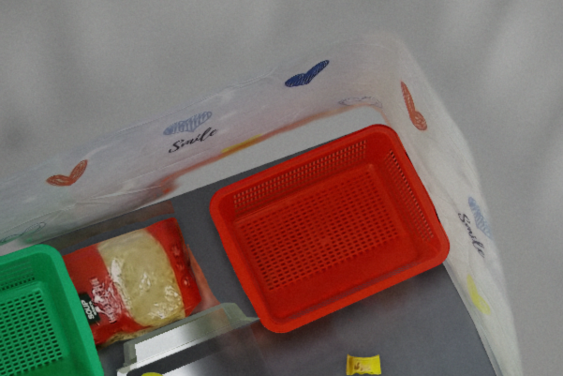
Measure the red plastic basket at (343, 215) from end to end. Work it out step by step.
Actual size ~ 33.9 cm
Edges: (234, 269), (423, 185)
Size in pixels = sqrt((423 - 234)**2 + (269 - 185)**2) = 207 px
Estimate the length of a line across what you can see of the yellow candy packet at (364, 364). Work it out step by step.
Actual size ~ 5.6 cm
Edges: (346, 364), (380, 364)
Size in pixels = 380 - 346 = 34 px
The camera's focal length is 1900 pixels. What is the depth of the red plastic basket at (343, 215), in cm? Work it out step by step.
Distance from the camera = focal length * actual size / size in pixels = 1900 * 33.9 / 207 = 311.2 cm
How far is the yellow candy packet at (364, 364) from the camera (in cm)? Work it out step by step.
Distance from the camera = focal length * actual size / size in pixels = 1900 * 5.6 / 34 = 312.9 cm
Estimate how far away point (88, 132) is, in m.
2.687
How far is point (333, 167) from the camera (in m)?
3.147
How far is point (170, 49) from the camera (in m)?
2.517
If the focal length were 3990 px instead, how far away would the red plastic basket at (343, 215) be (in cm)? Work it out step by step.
Distance from the camera = focal length * actual size / size in pixels = 3990 * 33.9 / 207 = 653.4 cm
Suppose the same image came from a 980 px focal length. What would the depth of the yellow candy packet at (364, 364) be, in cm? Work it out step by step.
Distance from the camera = focal length * actual size / size in pixels = 980 * 5.6 / 34 = 161.4 cm
